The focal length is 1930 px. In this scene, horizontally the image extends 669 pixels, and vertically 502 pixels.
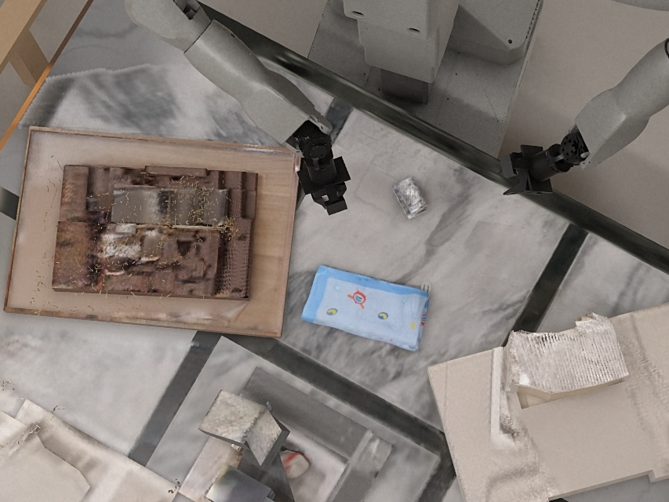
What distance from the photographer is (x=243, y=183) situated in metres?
4.286

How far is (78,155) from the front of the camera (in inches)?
171.10

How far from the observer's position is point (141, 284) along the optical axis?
13.879ft

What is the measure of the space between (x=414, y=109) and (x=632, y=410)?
964 millimetres

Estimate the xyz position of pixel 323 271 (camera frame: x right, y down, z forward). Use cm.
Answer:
(-2.4, 4.6, 425.0)

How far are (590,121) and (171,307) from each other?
3.388 feet

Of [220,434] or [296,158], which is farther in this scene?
[296,158]

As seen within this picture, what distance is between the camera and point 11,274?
4290mm

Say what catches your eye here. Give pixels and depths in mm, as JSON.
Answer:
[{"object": "light blue towel", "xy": [353, 308], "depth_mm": 4223}, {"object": "brown architectural model", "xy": [175, 256], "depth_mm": 4244}, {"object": "beige architectural model", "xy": [649, 391], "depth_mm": 4083}]

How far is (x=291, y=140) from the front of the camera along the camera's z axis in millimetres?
4006

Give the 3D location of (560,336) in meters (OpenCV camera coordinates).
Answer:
(0.469, 0.178, 4.005)

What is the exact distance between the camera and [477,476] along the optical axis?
4060mm

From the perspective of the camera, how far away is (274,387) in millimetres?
4209

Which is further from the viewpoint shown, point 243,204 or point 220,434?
point 243,204

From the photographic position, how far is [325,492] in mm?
4146

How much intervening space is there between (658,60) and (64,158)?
1393 millimetres

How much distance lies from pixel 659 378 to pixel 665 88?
689 millimetres
